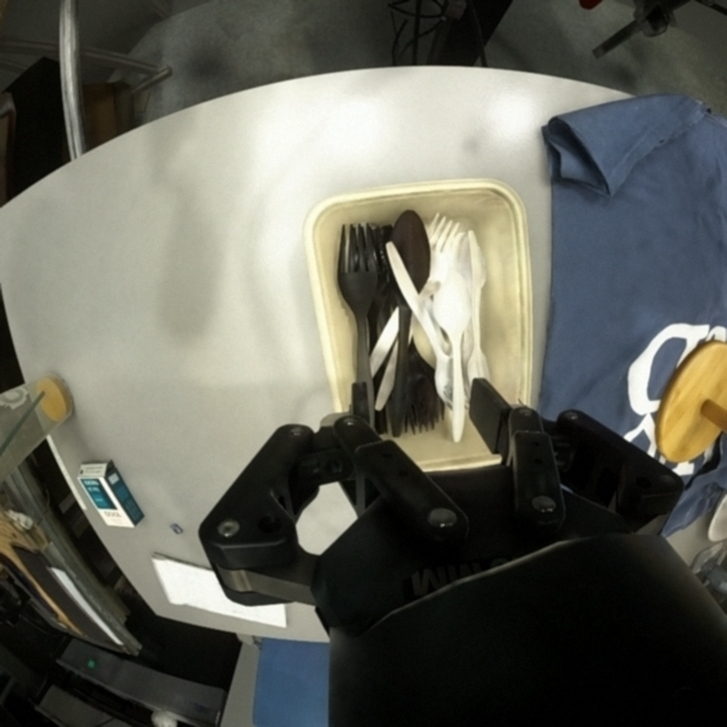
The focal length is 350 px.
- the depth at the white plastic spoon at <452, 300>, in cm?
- about 26.1 cm
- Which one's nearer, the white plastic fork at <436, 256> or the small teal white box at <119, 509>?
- the white plastic fork
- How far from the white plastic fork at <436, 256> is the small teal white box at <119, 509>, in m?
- about 0.479 m
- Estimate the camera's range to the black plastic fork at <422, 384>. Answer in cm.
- about 27.8 cm
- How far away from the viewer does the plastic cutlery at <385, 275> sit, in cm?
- about 24.8 cm
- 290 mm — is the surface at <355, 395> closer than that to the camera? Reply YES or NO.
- YES
